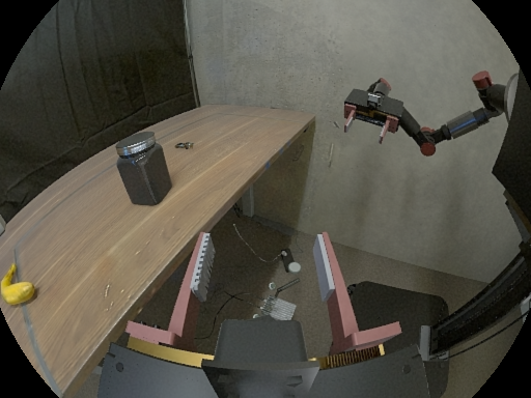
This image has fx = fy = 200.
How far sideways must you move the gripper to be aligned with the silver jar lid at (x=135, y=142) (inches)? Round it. 9 in left, roughly.
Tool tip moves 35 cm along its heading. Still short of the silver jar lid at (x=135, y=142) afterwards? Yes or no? No
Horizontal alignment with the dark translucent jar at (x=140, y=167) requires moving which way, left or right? For the dark translucent jar at (x=140, y=167), it's left.
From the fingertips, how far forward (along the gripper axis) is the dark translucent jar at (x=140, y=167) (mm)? The dark translucent jar at (x=140, y=167): 185 mm.
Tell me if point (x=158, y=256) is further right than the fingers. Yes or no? No
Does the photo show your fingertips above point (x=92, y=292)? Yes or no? Yes.
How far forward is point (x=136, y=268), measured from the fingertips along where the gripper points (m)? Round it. Estimated 0.04 m.
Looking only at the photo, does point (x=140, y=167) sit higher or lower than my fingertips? In the photo, point (x=140, y=167) appears higher than the fingertips.
